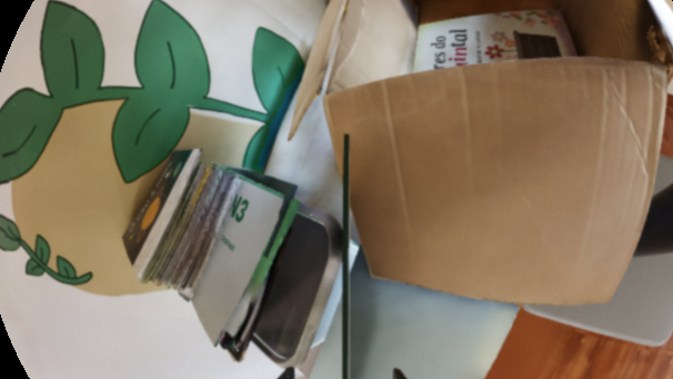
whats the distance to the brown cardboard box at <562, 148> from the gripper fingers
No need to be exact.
about 18 cm
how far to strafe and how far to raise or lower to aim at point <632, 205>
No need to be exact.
right: 20 cm; up: 6 cm
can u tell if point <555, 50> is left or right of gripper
right
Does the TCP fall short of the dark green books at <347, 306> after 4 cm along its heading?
no
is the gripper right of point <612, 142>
no
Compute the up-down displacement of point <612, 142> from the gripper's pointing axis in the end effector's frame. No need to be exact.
up: 10 cm
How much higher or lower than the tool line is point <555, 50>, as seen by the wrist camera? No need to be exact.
up: 26 cm
